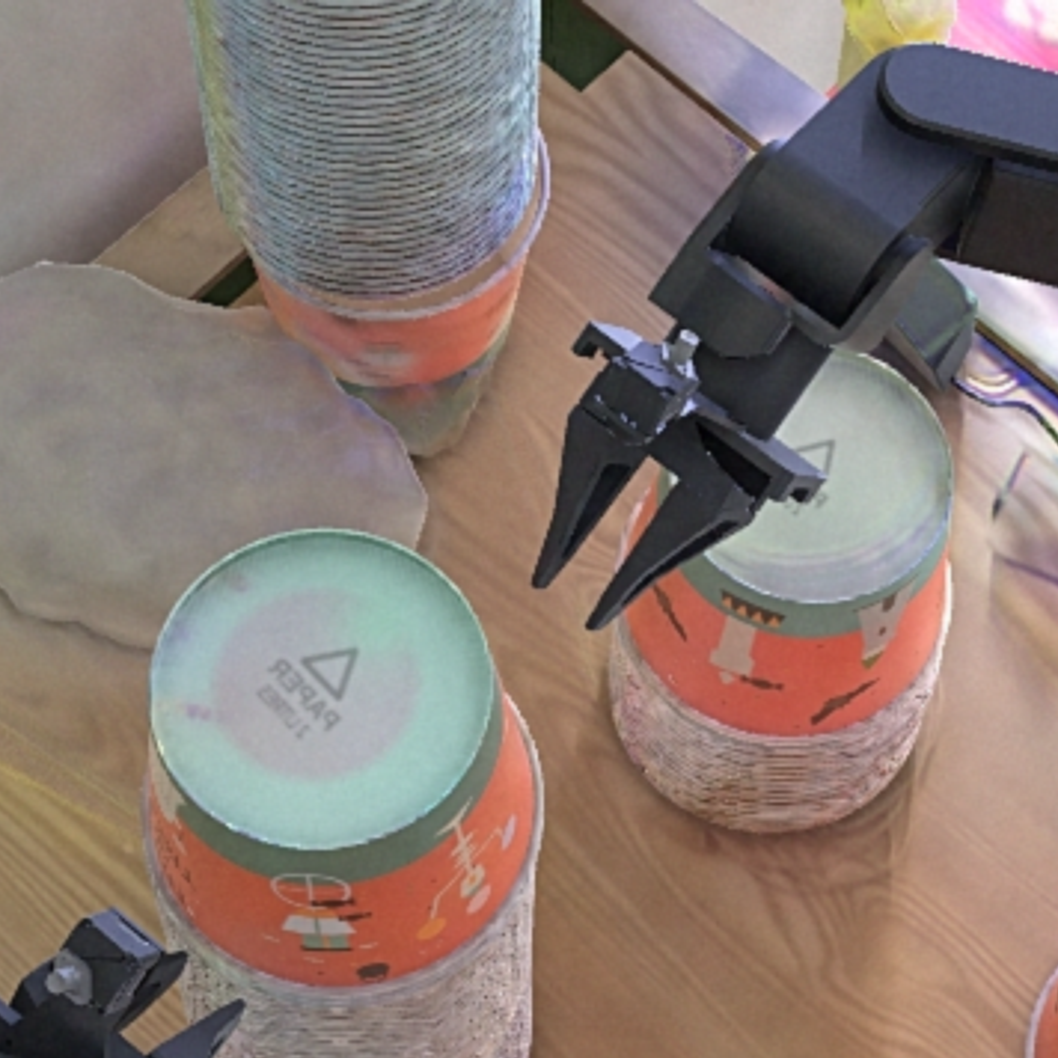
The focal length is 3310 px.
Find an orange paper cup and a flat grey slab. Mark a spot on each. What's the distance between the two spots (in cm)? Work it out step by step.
Orange paper cup: at (411, 756), depth ≈ 123.2 cm
Flat grey slab: at (135, 450), depth ≈ 168.5 cm
Difference across the image ≈ 23.0 cm
Depth difference = 168.5 - 123.2 = 45.3 cm
Straight-line distance = √(difference across the image² + depth difference²) = √(23.0² + 45.3²) = 50.8 cm
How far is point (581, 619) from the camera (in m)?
1.735
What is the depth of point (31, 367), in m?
1.705
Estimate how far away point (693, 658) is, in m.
1.541
